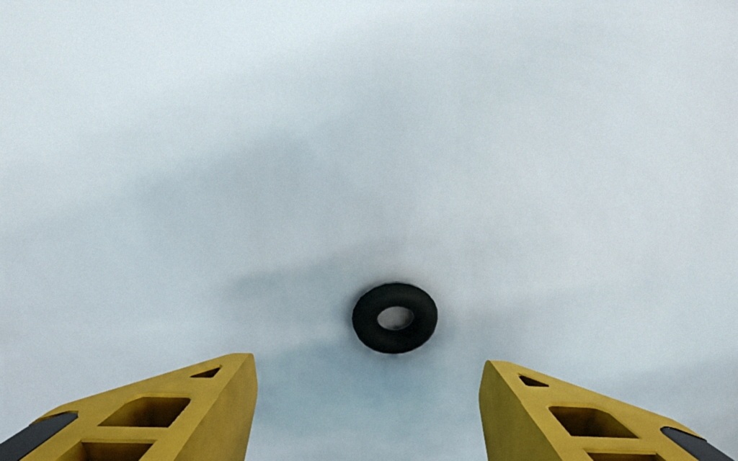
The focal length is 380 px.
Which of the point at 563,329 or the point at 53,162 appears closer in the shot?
the point at 53,162

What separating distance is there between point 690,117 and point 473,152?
0.050 metres

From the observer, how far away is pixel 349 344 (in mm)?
119

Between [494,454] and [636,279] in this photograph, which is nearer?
[494,454]

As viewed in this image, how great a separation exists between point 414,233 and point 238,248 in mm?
48

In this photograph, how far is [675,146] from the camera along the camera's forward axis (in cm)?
9.1

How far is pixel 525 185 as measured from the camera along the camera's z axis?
95 mm

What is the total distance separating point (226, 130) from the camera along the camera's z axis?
0.090 metres

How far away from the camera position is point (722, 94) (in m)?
0.085

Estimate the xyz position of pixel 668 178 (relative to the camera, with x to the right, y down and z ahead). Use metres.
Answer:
(0.075, -0.013, 0.094)

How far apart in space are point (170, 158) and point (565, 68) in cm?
9.5

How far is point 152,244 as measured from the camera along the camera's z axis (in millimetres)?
104

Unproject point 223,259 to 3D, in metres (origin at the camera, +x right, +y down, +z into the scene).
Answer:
(-0.041, 0.008, 0.106)

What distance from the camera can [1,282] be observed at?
11.0 cm

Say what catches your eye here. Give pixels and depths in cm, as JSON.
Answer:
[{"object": "black ring", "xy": [427, 318], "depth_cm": 10.6}]

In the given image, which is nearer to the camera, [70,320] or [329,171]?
[329,171]

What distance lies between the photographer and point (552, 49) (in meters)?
0.082

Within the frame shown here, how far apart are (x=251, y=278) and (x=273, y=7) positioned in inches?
2.71
